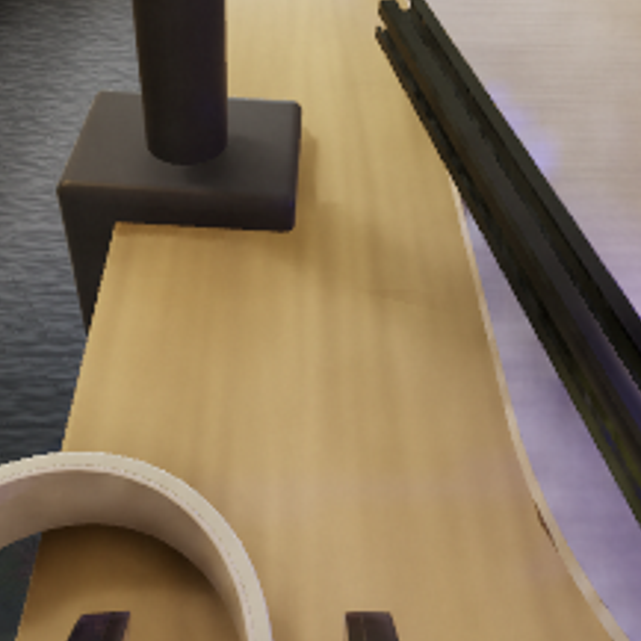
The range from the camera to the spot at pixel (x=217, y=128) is two hundred fifty-one millimetres.
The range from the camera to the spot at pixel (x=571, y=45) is three hundred twenty-nine millimetres.
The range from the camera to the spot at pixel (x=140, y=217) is two hundred fifty-four millimetres.
